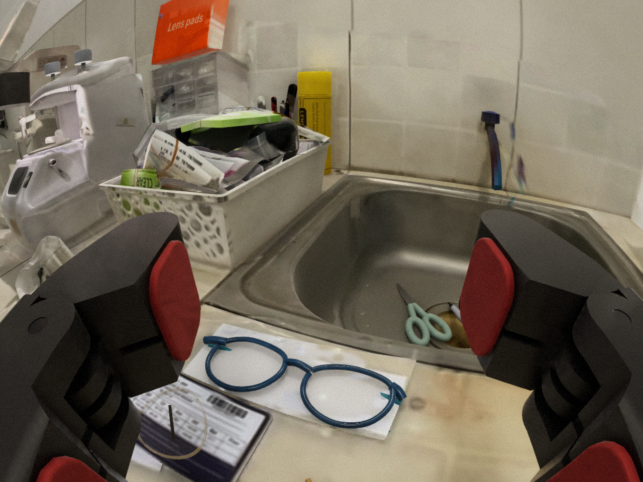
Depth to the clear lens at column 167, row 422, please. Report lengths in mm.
around 134 mm
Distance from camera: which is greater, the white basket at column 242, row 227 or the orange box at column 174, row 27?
the orange box
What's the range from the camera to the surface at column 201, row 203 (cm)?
around 25.2 cm
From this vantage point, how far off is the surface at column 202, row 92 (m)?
around 0.530 m
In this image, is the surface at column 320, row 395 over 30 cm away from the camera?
nope
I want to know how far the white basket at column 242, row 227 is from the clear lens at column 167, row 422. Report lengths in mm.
around 185 mm
